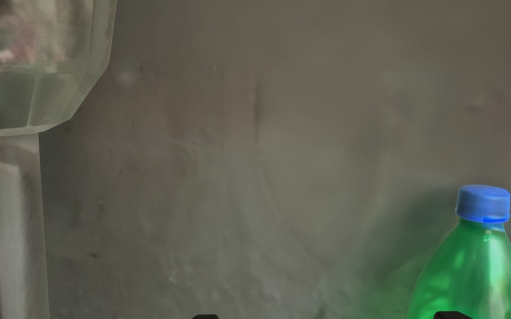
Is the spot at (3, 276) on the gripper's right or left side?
left
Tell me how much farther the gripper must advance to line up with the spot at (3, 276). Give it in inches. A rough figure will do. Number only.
1
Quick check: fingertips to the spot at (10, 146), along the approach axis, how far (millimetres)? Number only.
30
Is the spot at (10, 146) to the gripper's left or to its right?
left
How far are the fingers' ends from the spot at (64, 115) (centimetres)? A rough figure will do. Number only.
7
